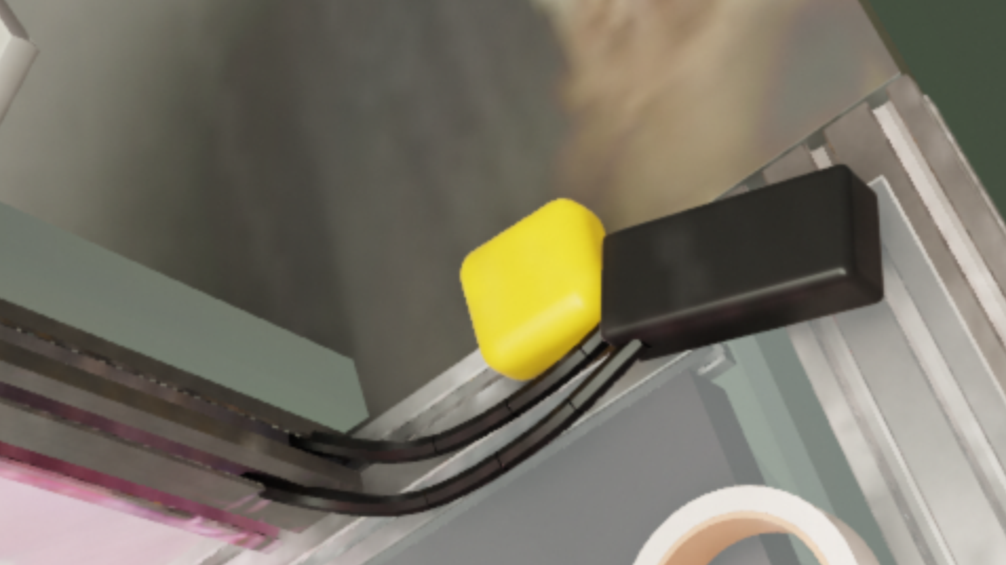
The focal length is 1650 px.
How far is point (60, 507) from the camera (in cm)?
71.4
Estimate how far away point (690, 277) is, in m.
0.628
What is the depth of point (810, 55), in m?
0.685
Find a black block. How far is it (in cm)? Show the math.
Pixel: (758, 279)
Opposite edges: (601, 297), (879, 228)
Size in pixels = √((879 - 601)² + (297 - 228)²) = 286 px
Physical size ≈ 11.2 cm
Depth = focal length × physical size / size in pixels = 1650 × 11.2 / 286 = 64.6 cm
